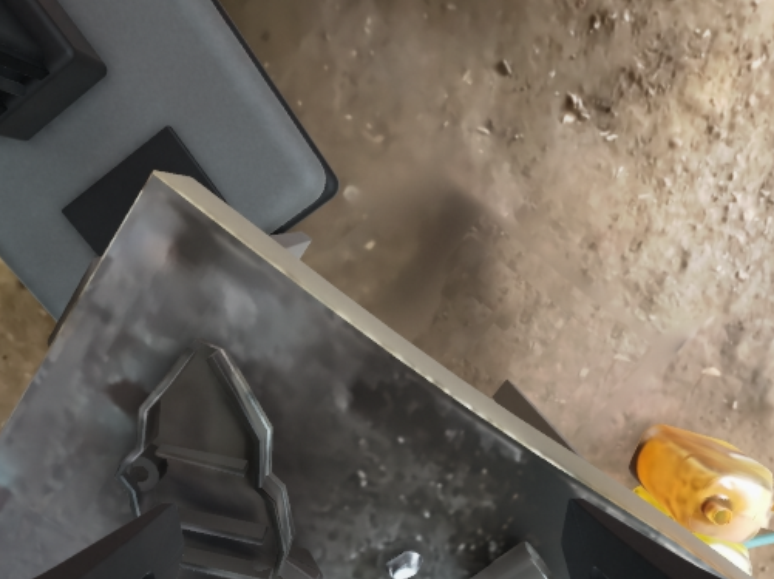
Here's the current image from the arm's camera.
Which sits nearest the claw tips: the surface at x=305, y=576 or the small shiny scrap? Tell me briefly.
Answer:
Should be the surface at x=305, y=576.
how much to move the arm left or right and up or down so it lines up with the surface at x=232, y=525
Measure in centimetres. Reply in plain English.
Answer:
6.1 centimetres left and 7.2 centimetres down to line up with the surface at x=232, y=525.
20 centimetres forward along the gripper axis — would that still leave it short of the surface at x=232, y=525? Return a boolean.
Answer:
False
